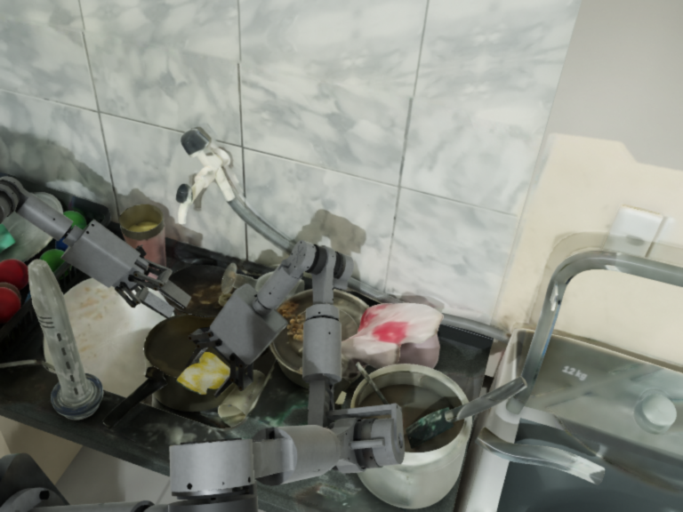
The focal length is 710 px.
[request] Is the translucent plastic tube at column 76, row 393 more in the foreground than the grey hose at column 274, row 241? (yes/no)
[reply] Yes.
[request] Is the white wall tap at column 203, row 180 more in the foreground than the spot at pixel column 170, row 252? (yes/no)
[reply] Yes.
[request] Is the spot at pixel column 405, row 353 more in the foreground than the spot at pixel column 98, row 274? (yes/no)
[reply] No.
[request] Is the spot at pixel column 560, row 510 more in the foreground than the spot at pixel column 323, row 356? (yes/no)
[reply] No.
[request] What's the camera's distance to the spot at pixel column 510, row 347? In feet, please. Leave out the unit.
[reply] 5
